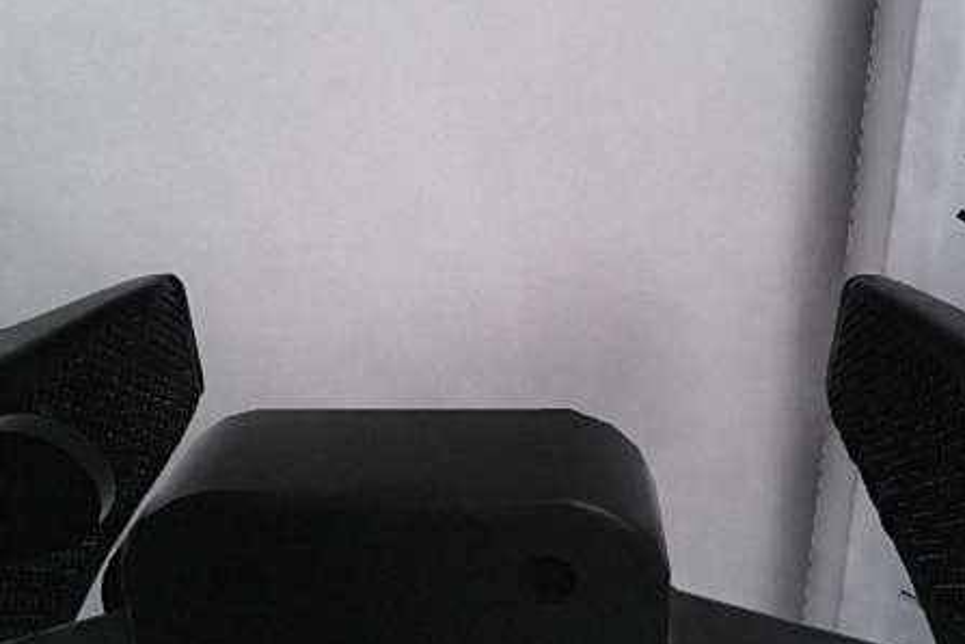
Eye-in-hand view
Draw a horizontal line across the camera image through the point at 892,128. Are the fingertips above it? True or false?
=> False.
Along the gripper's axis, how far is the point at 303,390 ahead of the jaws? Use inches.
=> About 2 in.
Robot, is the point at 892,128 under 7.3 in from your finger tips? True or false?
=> True.
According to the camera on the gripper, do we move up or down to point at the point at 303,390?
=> Down.
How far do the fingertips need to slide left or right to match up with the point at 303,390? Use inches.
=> 2 in to the left.
